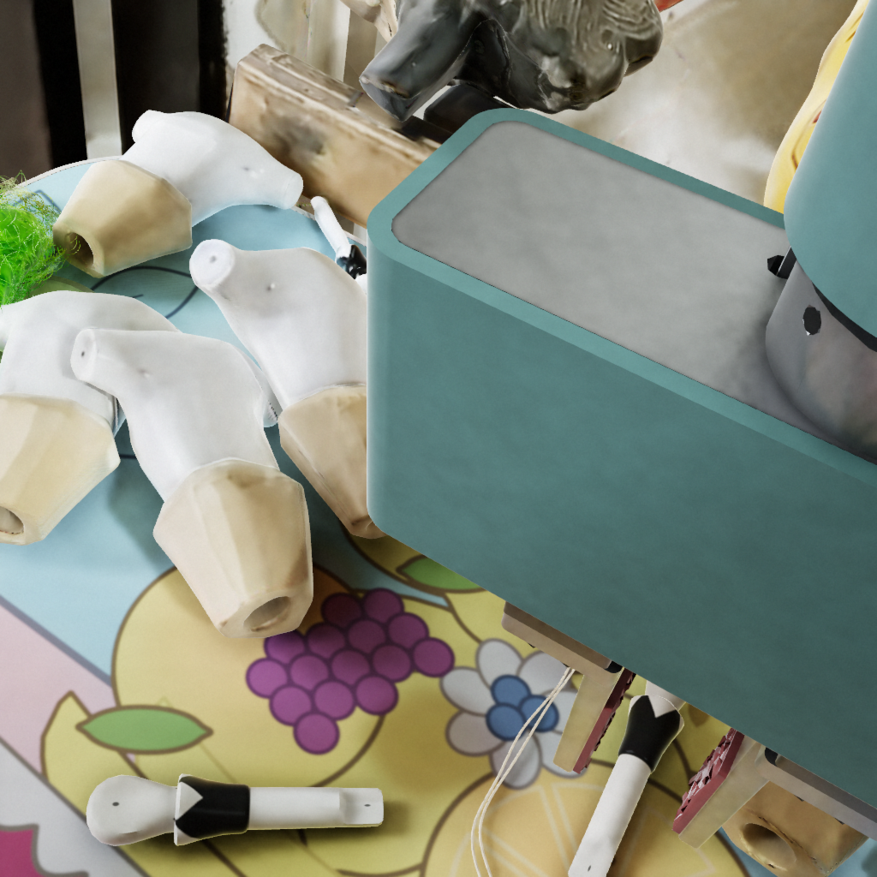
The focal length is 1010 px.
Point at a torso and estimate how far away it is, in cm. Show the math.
Location: (226, 452)
Opposite edges: (148, 330), (294, 629)
Apparent size = sqrt((294 - 148)^2 + (629 - 330)^2) = 333 px
Real size: about 10.5 cm
Distance = focal length * real size / apparent size = 1010 * 10.5 / 333 = 31.8 cm
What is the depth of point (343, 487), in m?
0.314
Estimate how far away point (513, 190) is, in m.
0.158
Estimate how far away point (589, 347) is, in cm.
13.8
